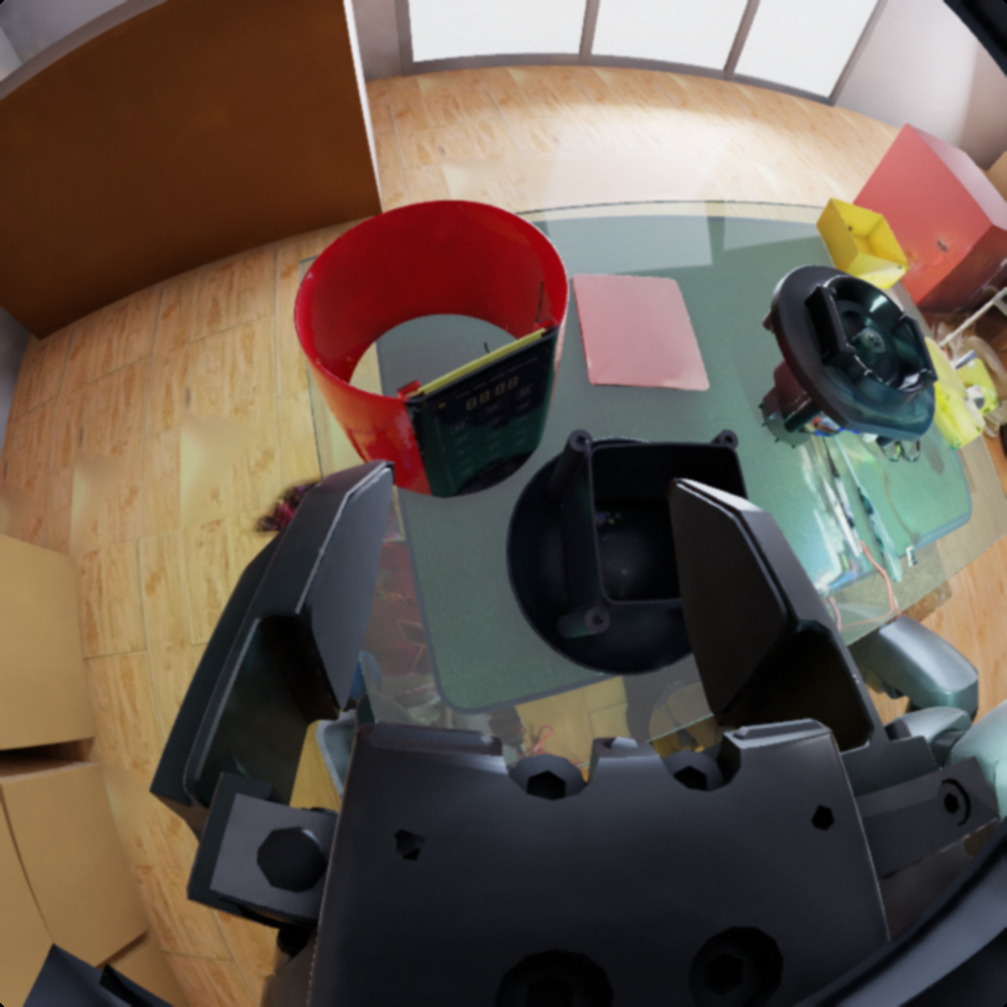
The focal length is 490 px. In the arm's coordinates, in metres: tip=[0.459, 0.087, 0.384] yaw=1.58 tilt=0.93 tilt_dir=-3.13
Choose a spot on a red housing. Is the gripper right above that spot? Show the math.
Red housing: pixel (494, 434)
Where the gripper would land: (500, 599)
Error right in the image ≈ -0.014 m
Error up in the image ≈ 0.112 m
Image right, in the arm's axes = (cos(yaw), sin(yaw)) = (cos(1.58), sin(1.58)) = (-0.009, 1.000)
Image up, in the arm's axes = (-sin(yaw), cos(yaw)) = (-1.000, -0.009)
Move = error right × image right + error up × image up = -0.014 × (-0.009, 1.000) + 0.112 × (-1.000, -0.009) = (-0.112, -0.015) m
New position = tip + move = (0.459, 0.087) + (-0.112, -0.015) = (0.347, 0.072) m
Distance to move = √((-0.112)² + (-0.015)²) = 0.113 m
Lined up (within 0.02 m)? 0.113 ≥ 0.02, so no
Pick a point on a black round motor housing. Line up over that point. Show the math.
Black round motor housing: pixel (873, 348)
Where the gripper would land: (500, 599)
Error right in the image ≈ 0.283 m
Error up in the image ≈ 0.185 m
Image right, in the arm's axes = (cos(yaw), sin(yaw)) = (cos(1.58), sin(1.58)) = (-0.009, 1.000)
Image up, in the arm's axes = (-sin(yaw), cos(yaw)) = (-1.000, -0.009)
Move = error right × image right + error up × image up = 0.283 × (-0.009, 1.000) + 0.185 × (-1.000, -0.009) = (-0.188, 0.281) m
New position = tip + move = (0.459, 0.087) + (-0.188, 0.281) = (0.271, 0.368) m
Distance to move = √((-0.188)² + 0.281²) = 0.338 m
Lined up already (within 0.02 m)? 0.338 ≥ 0.02, so no
